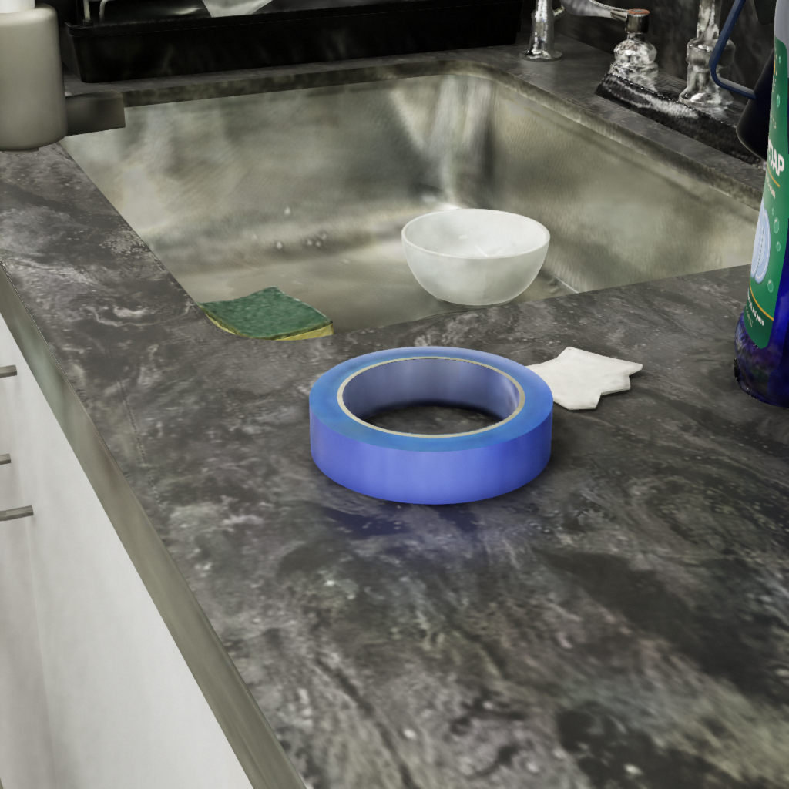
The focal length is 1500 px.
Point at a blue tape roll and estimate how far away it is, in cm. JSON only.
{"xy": [341, 449], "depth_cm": 61.9}
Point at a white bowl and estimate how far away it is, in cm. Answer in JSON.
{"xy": [486, 255], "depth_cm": 125.2}
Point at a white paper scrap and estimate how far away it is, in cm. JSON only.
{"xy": [595, 377], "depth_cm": 71.9}
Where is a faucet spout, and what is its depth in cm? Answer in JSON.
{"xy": [711, 12], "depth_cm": 108.9}
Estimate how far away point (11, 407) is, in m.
1.010
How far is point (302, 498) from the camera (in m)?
0.618
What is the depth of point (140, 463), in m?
0.645
